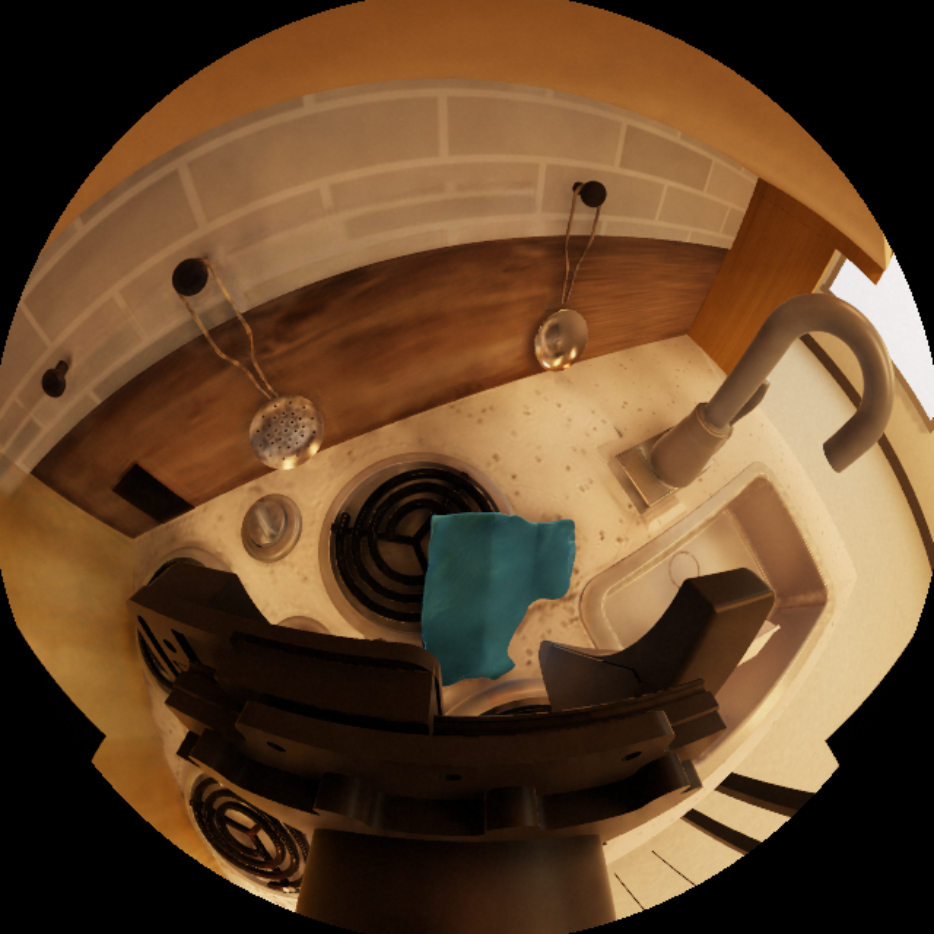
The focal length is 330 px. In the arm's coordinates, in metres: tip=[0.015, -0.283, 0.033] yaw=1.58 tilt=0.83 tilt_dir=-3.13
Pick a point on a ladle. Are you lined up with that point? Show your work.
Ladle: at (556, 355)
Where the gripper would land, going straight down: (463, 648)
Error right in the picture ~ 0.074 m
Error up in the picture ~ 0.208 m
Picture right, in the arm's axes = (cos(yaw), sin(yaw)) = (cos(1.58), sin(1.58)) = (-0.009, 1.000)
Picture up, in the arm's axes = (-sin(yaw), cos(yaw)) = (-1.000, -0.009)
Move = error right * picture right + error up * picture up = 0.074 * (-0.009, 1.000) + 0.208 * (-1.000, -0.009) = (-0.209, 0.072) m
Goal = tip + move = (0.015, -0.283) + (-0.209, 0.072) = (-0.194, -0.211) m
Length of the move = sqrt((-0.209)**2 + 0.072**2) = 0.221 m
Lined up (within 0.02 m)? 0.221 >= 0.02, so no
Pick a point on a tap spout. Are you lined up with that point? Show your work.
Tap spout: at (753, 369)
Where the gripper would land, going straight down: (463, 648)
Error right in the picture ~ 0.156 m
Error up in the picture ~ 0.114 m
Picture right, in the arm's axes = (cos(yaw), sin(yaw)) = (cos(1.58), sin(1.58)) = (-0.009, 1.000)
Picture up, in the arm's axes = (-sin(yaw), cos(yaw)) = (-1.000, -0.009)
Move = error right * picture right + error up * picture up = 0.156 * (-0.009, 1.000) + 0.114 * (-1.000, -0.009) = (-0.115, 0.155) m
Goal = tip + move = (0.015, -0.283) + (-0.115, 0.155) = (-0.100, -0.128) m
Length of the move = sqrt((-0.115)**2 + 0.155**2) = 0.193 m
Lined up (within 0.02 m)? 0.193 >= 0.02, so no
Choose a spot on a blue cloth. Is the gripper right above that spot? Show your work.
Blue cloth: at (501, 568)
Where the gripper would land, going straight down: (463, 648)
Error right in the picture ~ 0.020 m
Error up in the picture ~ 0.044 m
Picture right, in the arm's axes = (cos(yaw), sin(yaw)) = (cos(1.58), sin(1.58)) = (-0.009, 1.000)
Picture up, in the arm's axes = (-sin(yaw), cos(yaw)) = (-1.000, -0.009)
Move = error right * picture right + error up * picture up = 0.020 * (-0.009, 1.000) + 0.044 * (-1.000, -0.009) = (-0.044, 0.020) m
Goal = tip + move = (0.015, -0.283) + (-0.044, 0.020) = (-0.029, -0.263) m
Length of the move = sqrt((-0.044)**2 + 0.020**2) = 0.048 m
Lined up (within 0.02 m)? 0.048 >= 0.02, so no
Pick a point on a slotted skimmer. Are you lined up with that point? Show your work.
Slotted skimmer: at (278, 454)
Where the gripper would land, going straight down: (463, 648)
Error right in the picture ~ -0.126 m
Error up in the picture ~ 0.111 m
Picture right, in the arm's axes = (cos(yaw), sin(yaw)) = (cos(1.58), sin(1.58)) = (-0.009, 1.000)
Picture up, in the arm's axes = (-sin(yaw), cos(yaw)) = (-1.000, -0.009)
Move = error right * picture right + error up * picture up = -0.126 * (-0.009, 1.000) + 0.111 * (-1.000, -0.009) = (-0.110, -0.127) m
Goal = tip + move = (0.015, -0.283) + (-0.110, -0.127) = (-0.095, -0.410) m
Length of the move = sqrt((-0.110)**2 + (-0.127)**2) = 0.168 m
Lined up (within 0.02 m)? 0.168 >= 0.02, so no
